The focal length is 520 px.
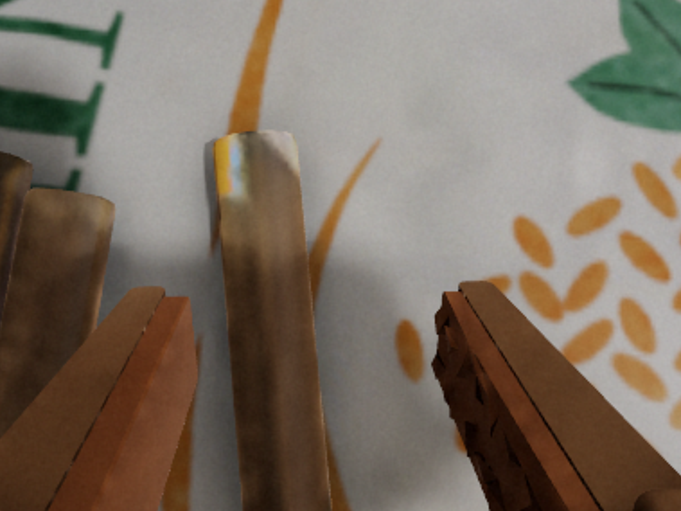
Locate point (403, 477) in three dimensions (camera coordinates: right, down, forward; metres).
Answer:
(0.012, 0.044, 0.107)

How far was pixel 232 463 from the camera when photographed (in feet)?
0.350

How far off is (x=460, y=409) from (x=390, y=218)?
0.191ft

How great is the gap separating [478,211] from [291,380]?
5.0cm

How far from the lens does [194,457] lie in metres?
0.106

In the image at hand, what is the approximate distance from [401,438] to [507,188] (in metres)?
0.055

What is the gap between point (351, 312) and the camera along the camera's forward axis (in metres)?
0.109

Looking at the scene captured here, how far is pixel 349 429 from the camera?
0.108 m

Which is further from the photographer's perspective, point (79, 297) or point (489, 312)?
point (79, 297)

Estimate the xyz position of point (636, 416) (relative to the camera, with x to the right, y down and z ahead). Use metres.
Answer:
(0.055, 0.030, 0.102)

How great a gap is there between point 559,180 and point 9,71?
0.385 ft

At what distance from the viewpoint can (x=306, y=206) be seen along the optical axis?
109mm

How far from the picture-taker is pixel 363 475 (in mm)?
108

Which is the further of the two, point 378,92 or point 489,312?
point 378,92

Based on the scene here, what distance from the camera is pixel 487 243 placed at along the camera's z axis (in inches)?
4.19

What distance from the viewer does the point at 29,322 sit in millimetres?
95

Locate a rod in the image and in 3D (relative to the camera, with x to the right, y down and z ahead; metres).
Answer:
[291, 461], at (-0.009, 0.038, 0.097)
